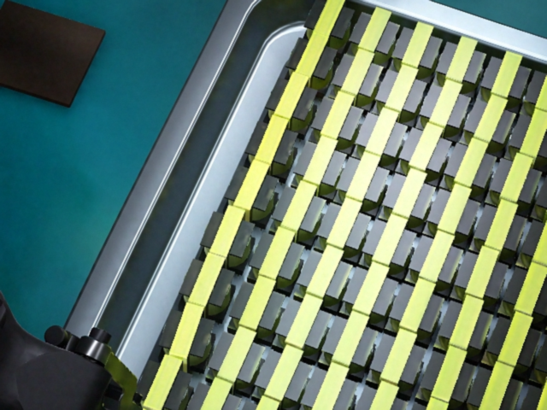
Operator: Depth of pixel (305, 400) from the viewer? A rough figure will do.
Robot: 70 centimetres
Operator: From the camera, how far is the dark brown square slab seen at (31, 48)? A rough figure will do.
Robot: 80 centimetres
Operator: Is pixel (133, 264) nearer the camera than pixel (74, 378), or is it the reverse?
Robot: pixel (74, 378)
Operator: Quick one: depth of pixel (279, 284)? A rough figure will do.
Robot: 73 centimetres
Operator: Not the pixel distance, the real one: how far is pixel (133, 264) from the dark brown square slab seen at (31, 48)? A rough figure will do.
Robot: 13 centimetres
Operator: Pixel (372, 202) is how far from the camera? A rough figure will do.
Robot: 75 centimetres
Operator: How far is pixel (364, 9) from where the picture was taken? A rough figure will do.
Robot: 80 centimetres
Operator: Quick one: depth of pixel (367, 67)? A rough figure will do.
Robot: 77 centimetres
